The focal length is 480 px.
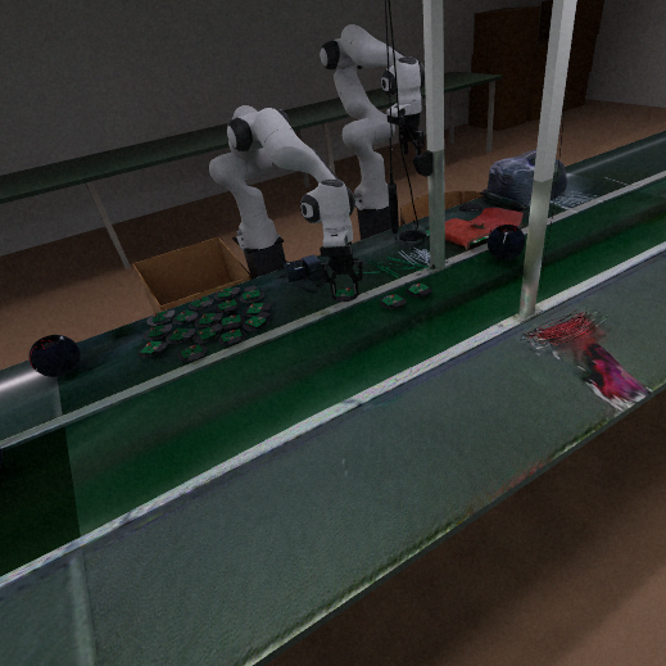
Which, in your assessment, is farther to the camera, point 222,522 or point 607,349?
point 607,349

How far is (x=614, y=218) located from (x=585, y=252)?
1.101 ft

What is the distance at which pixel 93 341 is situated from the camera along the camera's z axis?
5.502ft

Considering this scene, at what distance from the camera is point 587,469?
177.2 cm

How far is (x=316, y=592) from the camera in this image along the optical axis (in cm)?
83.5

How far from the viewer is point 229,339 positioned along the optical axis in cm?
153.9

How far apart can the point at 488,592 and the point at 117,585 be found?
1122mm

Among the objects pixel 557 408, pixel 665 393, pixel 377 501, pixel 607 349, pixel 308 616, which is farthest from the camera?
pixel 665 393

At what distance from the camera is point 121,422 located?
51.65 inches

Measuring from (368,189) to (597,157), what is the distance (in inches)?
50.93

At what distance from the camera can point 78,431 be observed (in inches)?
51.50

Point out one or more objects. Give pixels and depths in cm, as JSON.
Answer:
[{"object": "dark blue round shell", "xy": [512, 250], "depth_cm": 167.5}]

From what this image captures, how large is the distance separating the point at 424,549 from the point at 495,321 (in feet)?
2.600

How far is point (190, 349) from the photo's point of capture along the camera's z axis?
1.523 m

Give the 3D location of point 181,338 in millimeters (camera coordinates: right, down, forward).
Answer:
(-486, 23, 1587)

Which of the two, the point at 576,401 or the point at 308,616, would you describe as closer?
the point at 308,616

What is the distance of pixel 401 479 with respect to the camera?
100.7cm

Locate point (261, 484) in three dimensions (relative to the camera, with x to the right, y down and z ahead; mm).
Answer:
(-158, 342, 1057)
